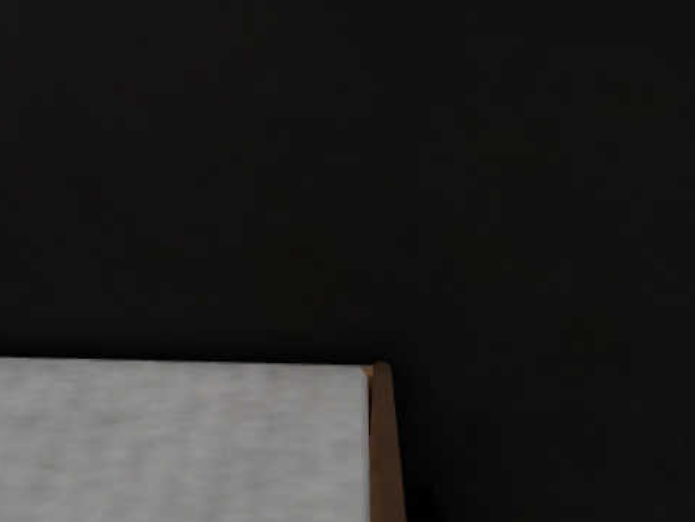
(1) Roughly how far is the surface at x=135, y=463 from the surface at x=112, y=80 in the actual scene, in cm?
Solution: 4.4 cm
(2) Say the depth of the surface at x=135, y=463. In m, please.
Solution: 0.090 m
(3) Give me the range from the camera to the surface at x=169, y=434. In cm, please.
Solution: 9.4 cm
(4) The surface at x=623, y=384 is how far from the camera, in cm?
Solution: 10.9 cm
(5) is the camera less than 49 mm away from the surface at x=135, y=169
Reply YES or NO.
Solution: NO
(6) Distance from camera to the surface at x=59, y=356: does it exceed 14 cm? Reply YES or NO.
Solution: NO
